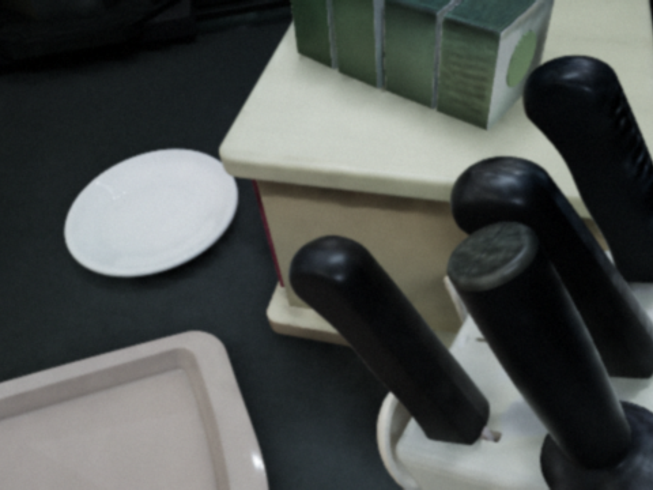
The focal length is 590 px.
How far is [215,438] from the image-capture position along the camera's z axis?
24.7 cm

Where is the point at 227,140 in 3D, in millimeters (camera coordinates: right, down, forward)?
(-35, -37, 214)

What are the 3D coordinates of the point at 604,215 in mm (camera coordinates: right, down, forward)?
(60, -6, 128)

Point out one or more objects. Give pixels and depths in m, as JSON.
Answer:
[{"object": "toy knife", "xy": [388, 319], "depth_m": 0.117}, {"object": "white dish", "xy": [181, 200], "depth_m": 0.354}, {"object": "toy sharpening steel", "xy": [538, 308], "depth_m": 0.087}]

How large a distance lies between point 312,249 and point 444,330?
0.536ft

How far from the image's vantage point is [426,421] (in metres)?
0.13

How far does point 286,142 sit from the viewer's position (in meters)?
0.21

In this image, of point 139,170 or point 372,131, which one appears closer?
point 372,131

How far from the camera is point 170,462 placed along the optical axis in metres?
0.25

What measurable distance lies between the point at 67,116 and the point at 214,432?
287 mm

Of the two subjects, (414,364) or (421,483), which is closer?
(414,364)

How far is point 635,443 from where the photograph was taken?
0.10 m

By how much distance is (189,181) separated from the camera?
36.3 cm

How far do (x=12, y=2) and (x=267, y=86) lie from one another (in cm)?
36.1

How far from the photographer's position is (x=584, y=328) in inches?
3.69

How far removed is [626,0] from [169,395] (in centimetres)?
26.2

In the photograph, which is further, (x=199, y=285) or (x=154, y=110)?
(x=154, y=110)

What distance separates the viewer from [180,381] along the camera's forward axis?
275 millimetres
